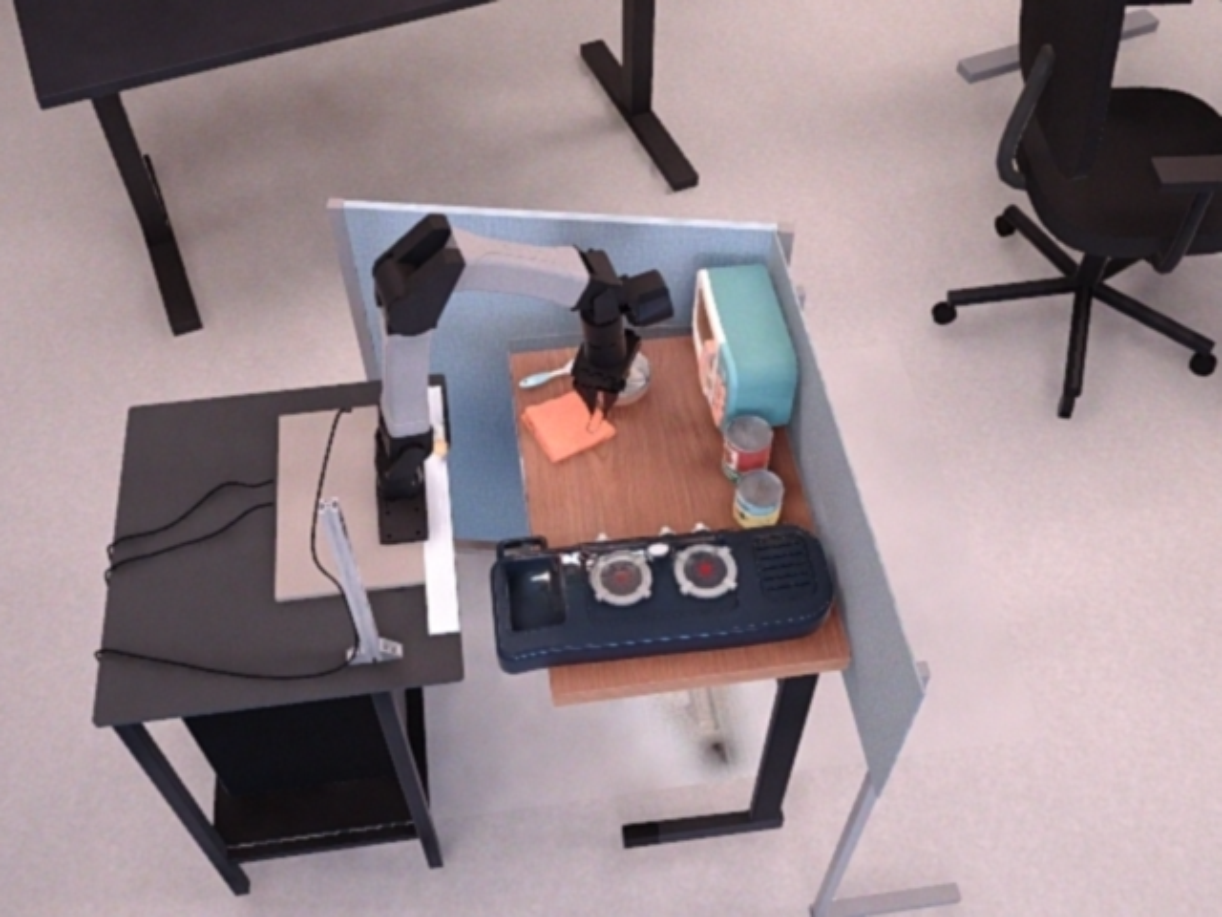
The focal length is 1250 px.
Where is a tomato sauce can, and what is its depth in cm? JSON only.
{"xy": [749, 442], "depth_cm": 176.5}
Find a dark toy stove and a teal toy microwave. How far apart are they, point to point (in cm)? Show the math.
Dark toy stove: at (692, 589), depth ≈ 164.9 cm
Teal toy microwave: at (737, 331), depth ≈ 178.6 cm
Offset in the image plane ≈ 36.1 cm
Depth offset = 178.6 - 164.9 = 13.7 cm
Straight-line distance = sqrt(offset in the image plane^2 + depth offset^2) = sqrt(36.1^2 + 13.7^2) = 38.6 cm
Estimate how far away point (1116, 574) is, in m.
2.562
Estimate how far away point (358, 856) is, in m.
2.208
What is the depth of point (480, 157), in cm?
334.9
